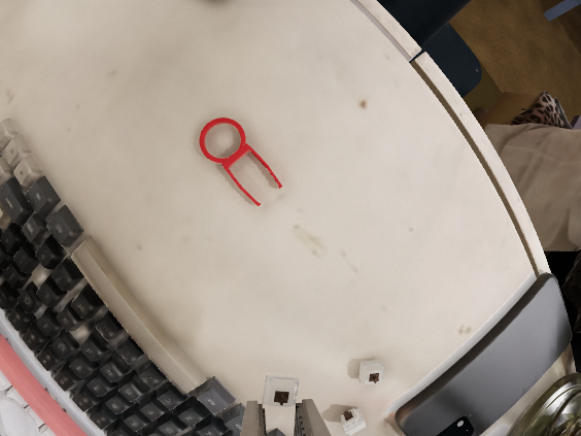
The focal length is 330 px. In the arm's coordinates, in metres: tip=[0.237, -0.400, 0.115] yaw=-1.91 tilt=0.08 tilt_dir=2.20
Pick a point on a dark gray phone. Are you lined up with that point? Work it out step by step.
Dark gray phone: at (454, 413)
Where the gripper would land: (276, 358)
Offset right in the picture ≈ 0.134 m
Offset up in the picture ≈ -0.050 m
Picture right, in the arm's axes = (cos(yaw), sin(yaw)) = (cos(-1.91), sin(-1.91)) = (-0.333, -0.943)
Picture up, in the arm's axes = (-sin(yaw), cos(yaw)) = (0.943, -0.333)
Move = offset right × picture right + offset up × picture up = 0.134 × (-0.333, -0.943) + (-0.050) × (0.943, -0.333) = (-0.092, -0.110) m
New position = tip + move = (0.237, -0.400) + (-0.092, -0.110) = (0.145, -0.510) m
Length of the move = √((-0.092)² + (-0.110)²) = 0.143 m
Lined up (within 0.02 m)? 0.143 ≥ 0.02, so no
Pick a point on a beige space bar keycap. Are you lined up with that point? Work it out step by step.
Beige space bar keycap: at (169, 360)
Where the gripper would land: (276, 358)
Offset right in the picture ≈ -0.066 m
Offset up in the picture ≈ 0.000 m
Picture right, in the arm's axes = (cos(yaw), sin(yaw)) = (cos(-1.91), sin(-1.91)) = (-0.333, -0.943)
Picture up, in the arm's axes = (-sin(yaw), cos(yaw)) = (0.943, -0.333)
Move = offset right × picture right + offset up × picture up = -0.066 × (-0.333, -0.943) + 0.000 × (0.943, -0.333) = (0.022, 0.062) m
New position = tip + move = (0.237, -0.400) + (0.022, 0.062) = (0.259, -0.338) m
Length of the move = √(0.022² + 0.062²) = 0.066 m
Lined up (within 0.02 m)? 0.066 ≥ 0.02, so no
